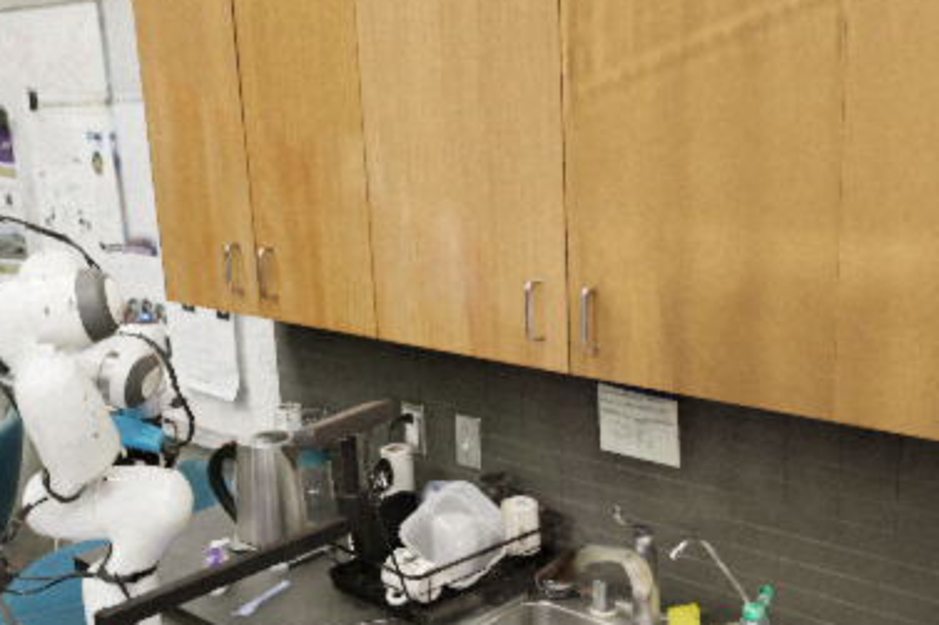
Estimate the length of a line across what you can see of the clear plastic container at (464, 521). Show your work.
True size ≈ 13.0 cm
Opposite edges: (428, 500), (475, 552)
Apparent size = √((475 - 428)² + (552 - 500)²) = 70 px
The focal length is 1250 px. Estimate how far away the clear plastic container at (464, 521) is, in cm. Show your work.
Depth = focal length · true size / apparent size = 1250 · 13.0 / 70 = 232.1 cm
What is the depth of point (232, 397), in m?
3.405
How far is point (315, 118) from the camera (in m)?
2.298
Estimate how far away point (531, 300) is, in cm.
202.8
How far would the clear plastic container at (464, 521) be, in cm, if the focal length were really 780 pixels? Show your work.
Depth = focal length · true size / apparent size = 780 · 13.0 / 70 = 144.9 cm
